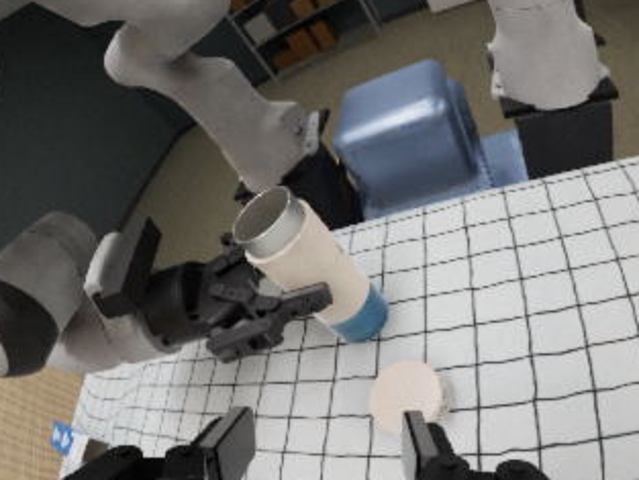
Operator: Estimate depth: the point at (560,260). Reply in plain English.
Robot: The depth of the point at (560,260) is 286 mm.
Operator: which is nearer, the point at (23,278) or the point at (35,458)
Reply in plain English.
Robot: Of the point at (23,278) and the point at (35,458), the camera is closer to the point at (23,278).
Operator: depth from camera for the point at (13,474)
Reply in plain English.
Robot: In camera coordinates, the point at (13,474) has a depth of 533 mm.
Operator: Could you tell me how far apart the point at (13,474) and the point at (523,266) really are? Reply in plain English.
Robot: The distance from the point at (13,474) to the point at (523,266) is 1070 mm.
